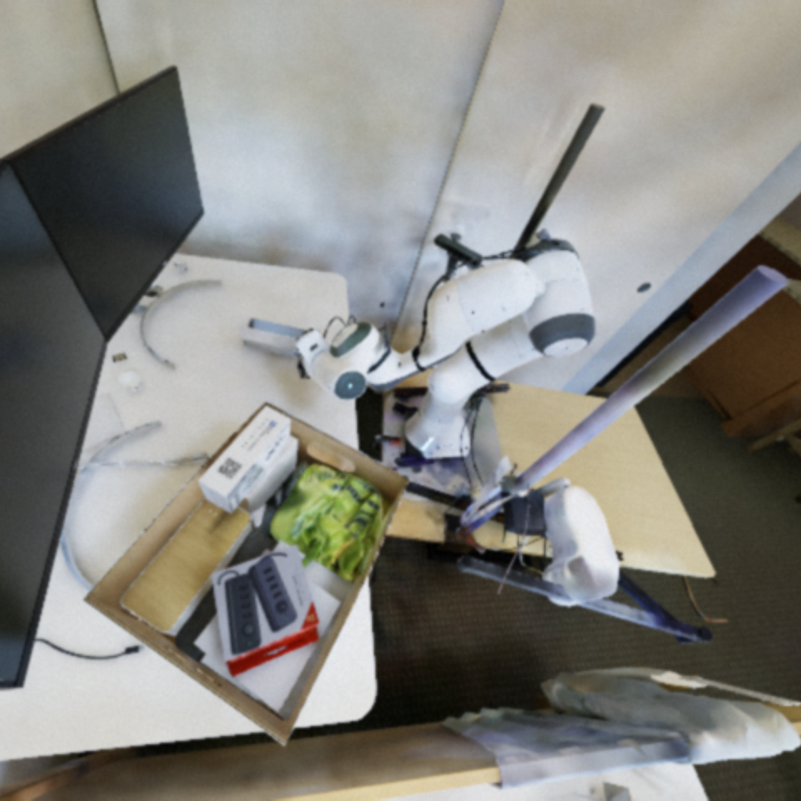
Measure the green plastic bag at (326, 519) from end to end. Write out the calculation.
Physical size ≈ 19.0 cm
Opposite edges: (283, 503), (377, 539)
Size in pixels = √((377 - 283)² + (539 - 503)²) = 101 px
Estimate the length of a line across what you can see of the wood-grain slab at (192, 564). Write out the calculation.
Physical size ≈ 8.7 cm
Opposite edges: (166, 545), (208, 576)
Size in pixels = √((208 - 166)² + (576 - 545)²) = 52 px
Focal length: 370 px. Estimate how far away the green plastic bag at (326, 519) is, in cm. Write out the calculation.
Distance from the camera = focal length × physical size / size in pixels = 370 × 19.0 / 101 = 69.6 cm
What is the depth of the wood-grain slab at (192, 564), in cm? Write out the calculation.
Distance from the camera = focal length × physical size / size in pixels = 370 × 8.7 / 52 = 61.9 cm
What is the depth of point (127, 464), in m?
0.825
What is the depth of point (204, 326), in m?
1.154
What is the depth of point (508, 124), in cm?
121.8
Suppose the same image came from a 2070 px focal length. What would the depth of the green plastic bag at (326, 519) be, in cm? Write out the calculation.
Distance from the camera = focal length × physical size / size in pixels = 2070 × 19.0 / 101 = 389.4 cm
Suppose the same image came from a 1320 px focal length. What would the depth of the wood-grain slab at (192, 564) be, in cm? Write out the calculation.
Distance from the camera = focal length × physical size / size in pixels = 1320 × 8.7 / 52 = 220.8 cm
